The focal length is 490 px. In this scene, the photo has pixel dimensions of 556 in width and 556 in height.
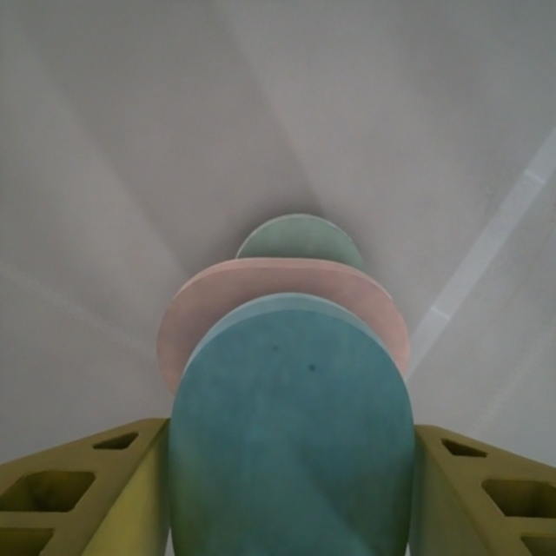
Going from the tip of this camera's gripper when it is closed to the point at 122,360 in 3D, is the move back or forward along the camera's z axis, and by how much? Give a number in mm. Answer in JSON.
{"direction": "forward", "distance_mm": 76}

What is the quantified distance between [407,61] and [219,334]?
0.387 feet

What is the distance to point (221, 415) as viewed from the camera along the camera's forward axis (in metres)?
0.076

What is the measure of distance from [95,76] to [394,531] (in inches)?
5.93

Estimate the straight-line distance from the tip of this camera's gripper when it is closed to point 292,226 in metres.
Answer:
0.060

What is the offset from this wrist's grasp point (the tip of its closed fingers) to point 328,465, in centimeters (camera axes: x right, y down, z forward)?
(0.5, -0.2, -2.0)

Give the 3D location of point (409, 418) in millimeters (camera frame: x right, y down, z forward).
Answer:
(21, 22, 78)

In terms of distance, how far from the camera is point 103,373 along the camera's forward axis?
0.174 m

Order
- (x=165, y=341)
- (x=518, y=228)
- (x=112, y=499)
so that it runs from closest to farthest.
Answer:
(x=112, y=499), (x=165, y=341), (x=518, y=228)

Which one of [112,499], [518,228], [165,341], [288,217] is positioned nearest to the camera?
[112,499]

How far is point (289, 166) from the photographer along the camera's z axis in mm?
159

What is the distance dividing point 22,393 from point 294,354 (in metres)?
0.141

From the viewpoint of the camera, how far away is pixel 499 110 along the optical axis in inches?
6.07

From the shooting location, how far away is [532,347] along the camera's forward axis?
168 millimetres

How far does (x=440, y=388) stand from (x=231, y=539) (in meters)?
0.113

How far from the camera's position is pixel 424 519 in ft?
0.256

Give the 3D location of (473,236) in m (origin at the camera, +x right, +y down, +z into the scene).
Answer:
(0.064, -0.014, 0.162)

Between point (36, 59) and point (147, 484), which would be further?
point (36, 59)

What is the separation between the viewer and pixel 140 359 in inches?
6.80

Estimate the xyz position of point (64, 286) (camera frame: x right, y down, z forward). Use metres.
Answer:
(-0.073, 0.003, 0.168)

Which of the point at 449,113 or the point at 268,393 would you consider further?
the point at 449,113

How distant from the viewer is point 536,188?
0.519ft

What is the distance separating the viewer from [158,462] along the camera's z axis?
0.082 m

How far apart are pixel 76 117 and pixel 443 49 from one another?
11.8 cm

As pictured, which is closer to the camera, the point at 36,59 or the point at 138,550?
the point at 138,550

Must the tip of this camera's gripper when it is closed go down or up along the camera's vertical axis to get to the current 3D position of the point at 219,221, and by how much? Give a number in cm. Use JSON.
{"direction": "up", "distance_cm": 5.0}

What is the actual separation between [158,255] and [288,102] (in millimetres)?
66
